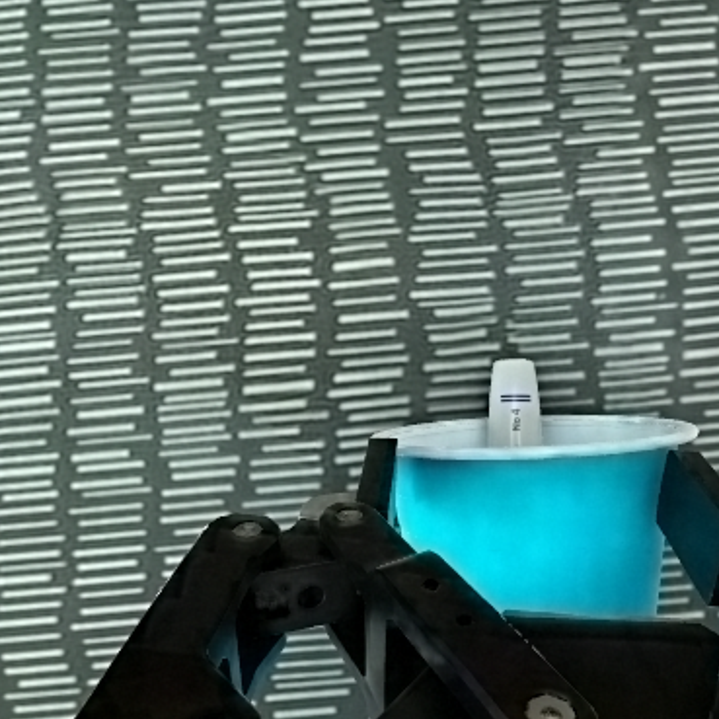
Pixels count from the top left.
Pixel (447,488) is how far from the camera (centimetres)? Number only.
15.6

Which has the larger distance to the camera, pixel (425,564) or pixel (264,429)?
pixel (264,429)

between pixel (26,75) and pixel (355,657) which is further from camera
pixel (26,75)

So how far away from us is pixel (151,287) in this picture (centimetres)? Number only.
25.8

